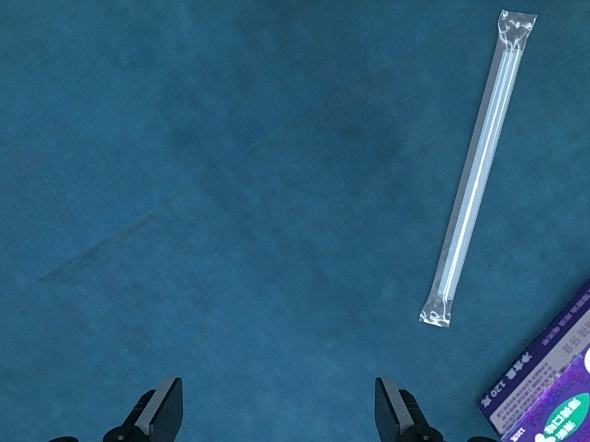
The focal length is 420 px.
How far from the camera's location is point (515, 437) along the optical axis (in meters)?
0.305

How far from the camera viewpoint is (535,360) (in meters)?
0.321

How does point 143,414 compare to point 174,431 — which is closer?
point 143,414

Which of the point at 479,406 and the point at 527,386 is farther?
the point at 479,406

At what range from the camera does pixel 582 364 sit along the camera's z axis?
0.294 m

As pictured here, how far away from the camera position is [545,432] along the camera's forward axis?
305 millimetres

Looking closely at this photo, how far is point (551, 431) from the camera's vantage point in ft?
1.001

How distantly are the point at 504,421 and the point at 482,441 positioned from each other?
218mm

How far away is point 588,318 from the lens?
0.304 metres

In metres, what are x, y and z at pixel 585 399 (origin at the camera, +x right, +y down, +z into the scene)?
(0.208, 0.129, 0.300)

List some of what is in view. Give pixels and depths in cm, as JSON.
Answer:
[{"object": "clear plastic wrapped straw", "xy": [451, 251], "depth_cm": 30.8}]

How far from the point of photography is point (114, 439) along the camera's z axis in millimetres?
136

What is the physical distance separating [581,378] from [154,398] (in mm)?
293

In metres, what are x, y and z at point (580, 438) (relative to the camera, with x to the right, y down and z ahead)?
(0.209, 0.160, 0.307)

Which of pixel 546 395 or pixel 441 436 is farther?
pixel 546 395

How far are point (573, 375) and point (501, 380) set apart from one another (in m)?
0.055

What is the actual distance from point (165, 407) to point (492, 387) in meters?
0.285

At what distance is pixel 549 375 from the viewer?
0.994 ft
